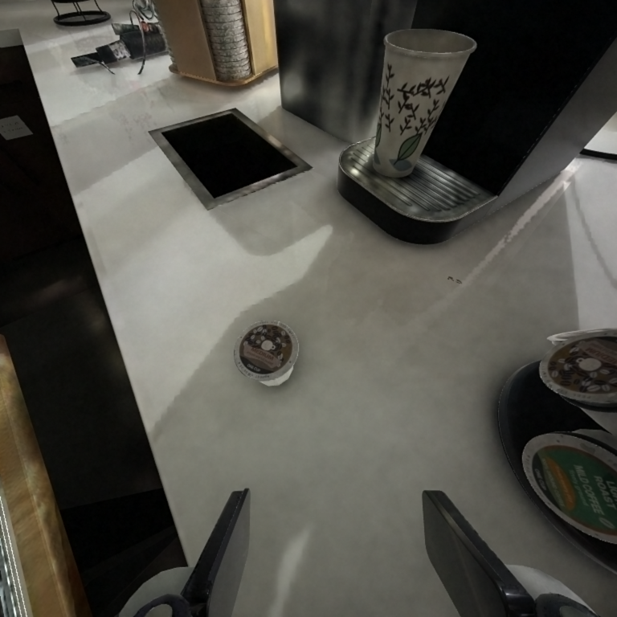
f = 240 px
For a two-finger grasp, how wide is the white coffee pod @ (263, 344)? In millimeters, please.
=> Best guess: 50 mm.
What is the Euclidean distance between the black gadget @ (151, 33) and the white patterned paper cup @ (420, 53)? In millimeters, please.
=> I'd say 915 mm.
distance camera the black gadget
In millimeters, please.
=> 682 mm or so.
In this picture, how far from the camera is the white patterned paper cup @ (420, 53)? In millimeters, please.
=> Close to 208 mm.
